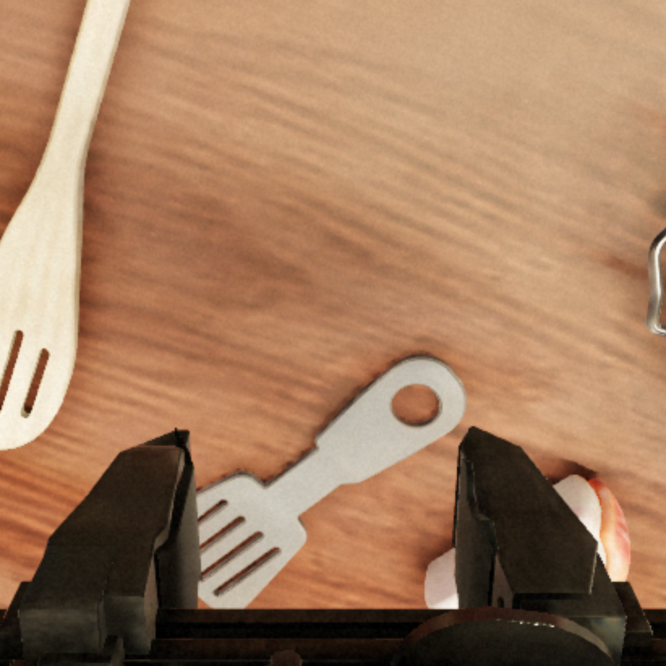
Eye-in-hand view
Could you tell me how far apart the gray slotted spatula at (375, 435) and the wooden slotted spatula at (47, 264) really are?
about 0.091 m
Is the surface at (566, 88) at less than 0.1 m from the camera?
no
how far is the surface at (493, 276) from the surface at (281, 55) in real life
about 0.072 m
